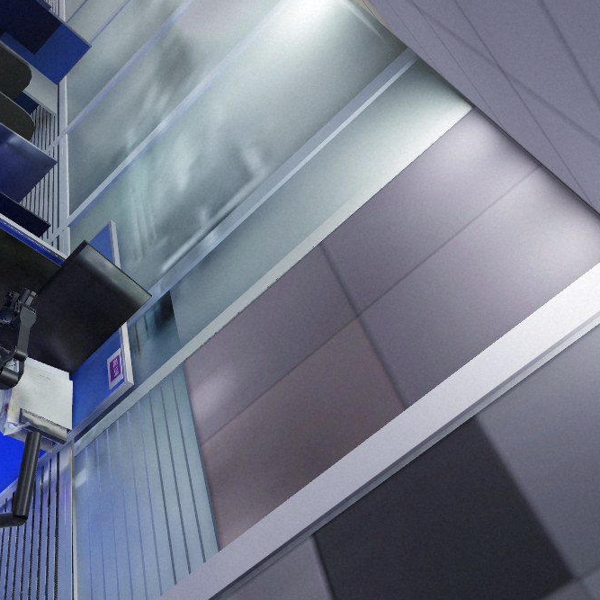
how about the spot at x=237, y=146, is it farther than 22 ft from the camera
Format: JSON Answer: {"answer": false}
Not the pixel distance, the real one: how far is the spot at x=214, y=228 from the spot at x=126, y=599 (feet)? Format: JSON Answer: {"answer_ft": 4.8}
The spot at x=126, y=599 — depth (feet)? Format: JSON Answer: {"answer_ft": 7.2}
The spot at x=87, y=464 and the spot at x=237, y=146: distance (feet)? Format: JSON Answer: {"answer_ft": 5.1}
